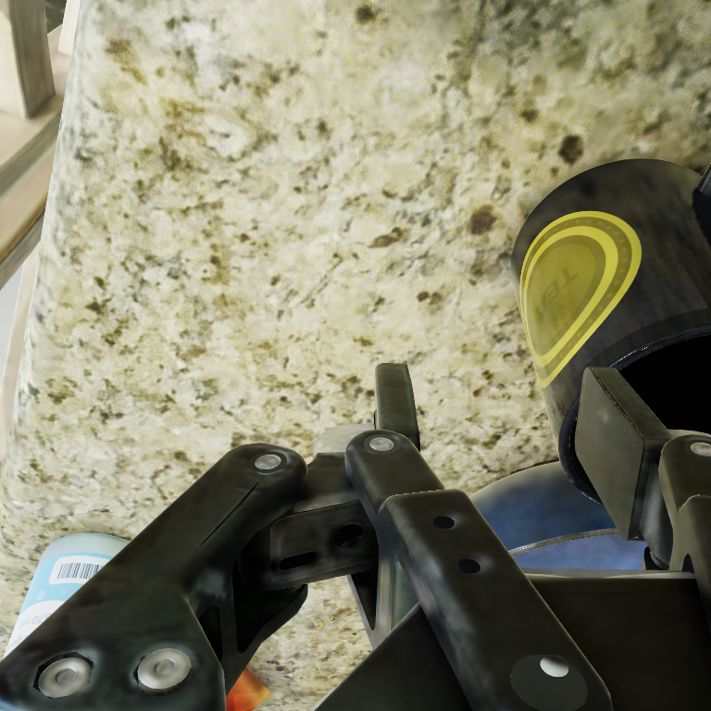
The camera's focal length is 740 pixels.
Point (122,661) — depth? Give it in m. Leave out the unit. 0.078
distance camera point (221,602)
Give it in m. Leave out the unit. 0.100
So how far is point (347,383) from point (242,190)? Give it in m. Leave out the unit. 0.106
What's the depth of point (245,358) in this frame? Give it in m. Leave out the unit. 0.333
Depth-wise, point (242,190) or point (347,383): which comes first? point (242,190)
